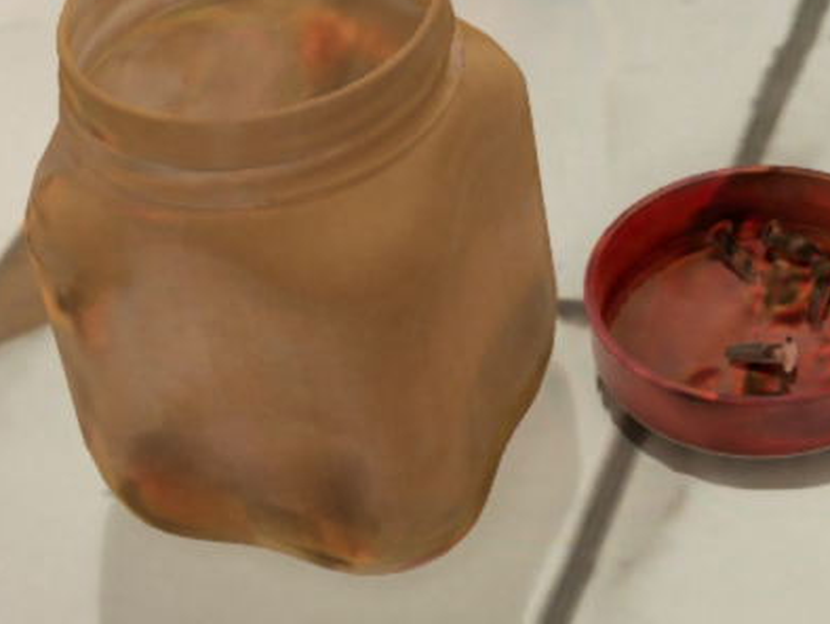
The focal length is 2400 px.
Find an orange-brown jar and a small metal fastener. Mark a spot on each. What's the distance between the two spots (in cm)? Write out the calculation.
Orange-brown jar: at (392, 254), depth ≈ 35.7 cm
Small metal fastener: at (721, 237), depth ≈ 45.0 cm
Gap across the image ≈ 5.6 cm
Depth gap = 45.0 - 35.7 = 9.3 cm
Straight-line distance = √(gap across the image² + depth gap²) = √(5.6² + 9.3²) = 10.9 cm
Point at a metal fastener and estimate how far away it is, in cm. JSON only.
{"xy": [765, 348], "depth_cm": 42.7}
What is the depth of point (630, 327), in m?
0.441
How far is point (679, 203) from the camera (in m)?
0.452
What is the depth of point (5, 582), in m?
0.408
